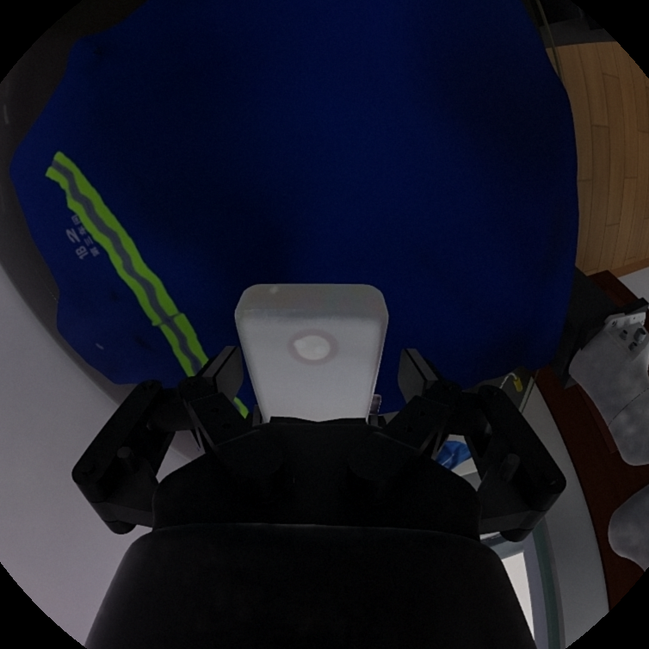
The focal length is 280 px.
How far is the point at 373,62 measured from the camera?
0.487 feet

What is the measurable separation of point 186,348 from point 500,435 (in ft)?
1.209

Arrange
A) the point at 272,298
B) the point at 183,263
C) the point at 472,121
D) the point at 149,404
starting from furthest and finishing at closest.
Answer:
the point at 183,263, the point at 472,121, the point at 272,298, the point at 149,404

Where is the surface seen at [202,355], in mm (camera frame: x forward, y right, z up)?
(354, -166, -42)

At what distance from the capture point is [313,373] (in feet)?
0.473

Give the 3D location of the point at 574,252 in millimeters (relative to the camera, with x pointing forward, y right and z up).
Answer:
(248, 322, 92)

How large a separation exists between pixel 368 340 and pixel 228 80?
0.229 metres

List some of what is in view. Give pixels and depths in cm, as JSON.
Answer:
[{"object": "white charger block", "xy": [337, 326], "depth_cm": 12.4}]

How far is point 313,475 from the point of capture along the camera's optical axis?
2.44 inches

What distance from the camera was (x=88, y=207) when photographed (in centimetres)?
21.4

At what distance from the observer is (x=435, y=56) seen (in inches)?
5.47

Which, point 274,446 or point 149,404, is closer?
point 274,446

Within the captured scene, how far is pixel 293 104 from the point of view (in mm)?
175

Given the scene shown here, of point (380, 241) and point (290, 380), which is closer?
point (290, 380)

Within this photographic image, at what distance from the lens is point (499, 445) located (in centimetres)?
7.2

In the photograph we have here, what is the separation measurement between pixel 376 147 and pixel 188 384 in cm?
22.1

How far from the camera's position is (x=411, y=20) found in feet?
0.387

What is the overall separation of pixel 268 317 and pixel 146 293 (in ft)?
0.858
